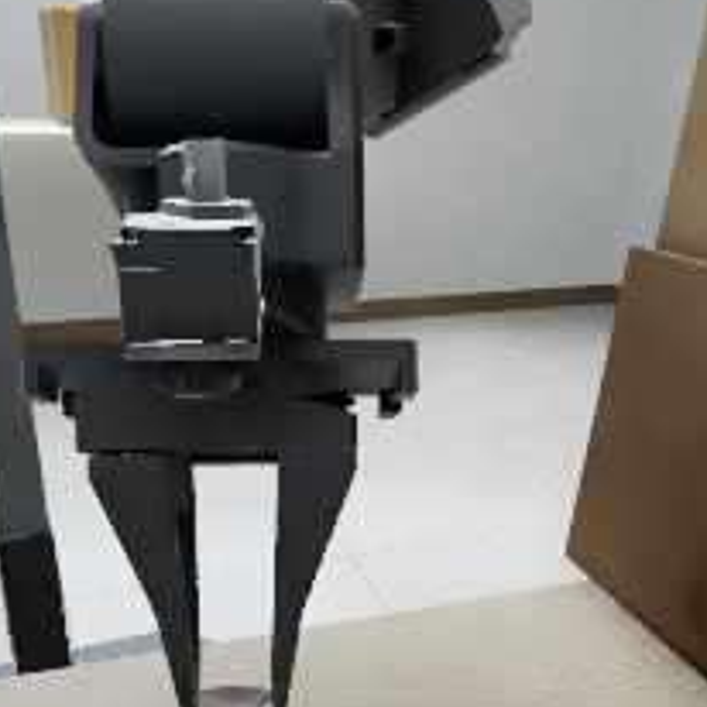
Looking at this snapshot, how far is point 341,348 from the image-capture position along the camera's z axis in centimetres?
25.1

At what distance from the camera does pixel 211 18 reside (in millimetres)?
268

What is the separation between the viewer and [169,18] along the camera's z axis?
0.268 meters

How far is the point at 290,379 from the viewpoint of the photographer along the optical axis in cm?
27.6

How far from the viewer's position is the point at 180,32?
267 millimetres
